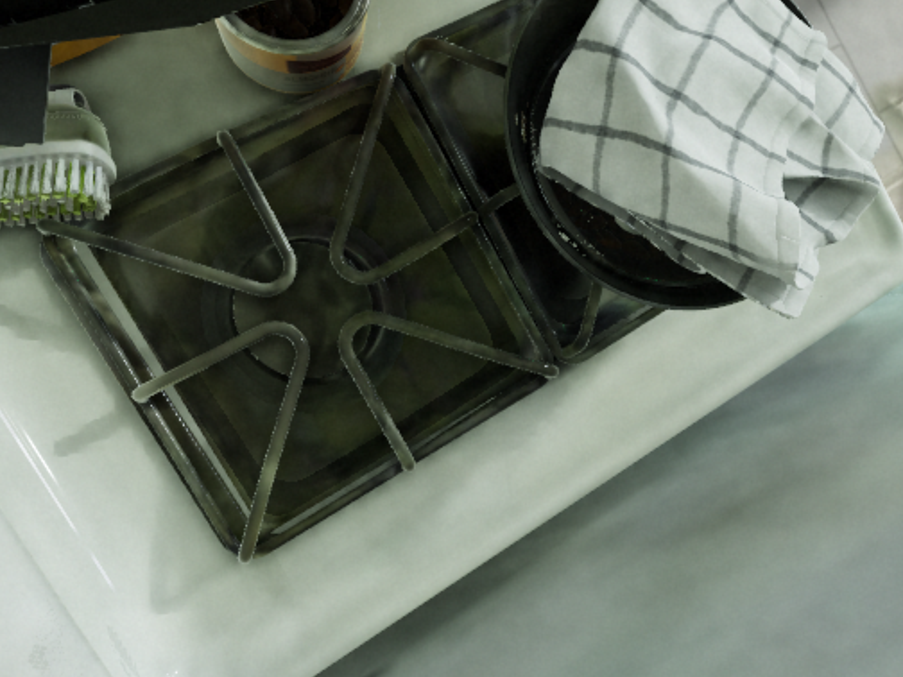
width of the white checked towel at [644, 138] (millimeters): 175
the white checked towel at [644, 138]/the frying pan at [541, 31] farther from lens: frying pan
